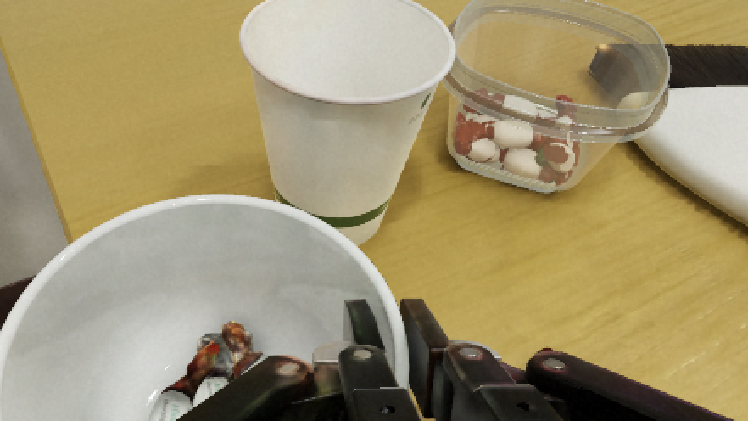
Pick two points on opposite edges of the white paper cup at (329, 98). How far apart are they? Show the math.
Real span ≈ 7.9 cm
Endpoints: (246, 60), (415, 137)
Span in the image = √((415 - 246)² + (137 - 60)²) = 186 px
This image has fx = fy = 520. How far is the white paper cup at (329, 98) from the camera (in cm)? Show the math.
Distance from the camera = focal length × real span / span in the image = 520 × 7.9 / 186 = 22.1 cm
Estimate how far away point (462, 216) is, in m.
0.307
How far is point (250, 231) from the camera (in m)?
0.197
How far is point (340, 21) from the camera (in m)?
0.255
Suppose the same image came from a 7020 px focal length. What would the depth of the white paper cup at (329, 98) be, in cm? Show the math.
Distance from the camera = focal length × real span / span in the image = 7020 × 7.9 / 186 = 298.2 cm
